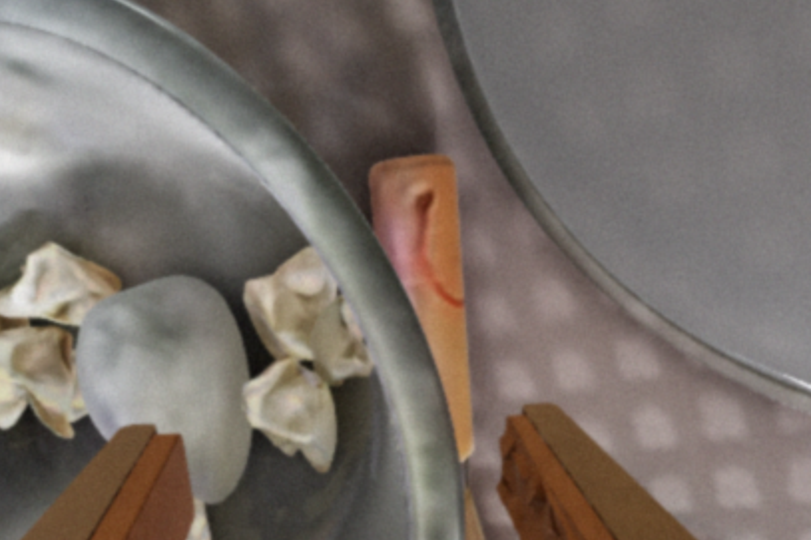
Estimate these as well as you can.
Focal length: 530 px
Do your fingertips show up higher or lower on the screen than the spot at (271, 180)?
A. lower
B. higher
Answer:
A
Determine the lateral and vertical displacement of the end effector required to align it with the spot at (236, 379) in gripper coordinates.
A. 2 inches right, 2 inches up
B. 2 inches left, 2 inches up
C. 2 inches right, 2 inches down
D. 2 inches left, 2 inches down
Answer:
D
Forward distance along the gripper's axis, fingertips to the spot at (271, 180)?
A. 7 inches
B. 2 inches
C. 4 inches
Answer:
B
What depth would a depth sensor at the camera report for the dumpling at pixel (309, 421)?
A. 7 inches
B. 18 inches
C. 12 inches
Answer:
A
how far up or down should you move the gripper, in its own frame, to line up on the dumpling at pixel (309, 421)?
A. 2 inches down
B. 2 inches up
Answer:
A
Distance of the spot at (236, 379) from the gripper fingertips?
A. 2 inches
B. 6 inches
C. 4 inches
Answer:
B
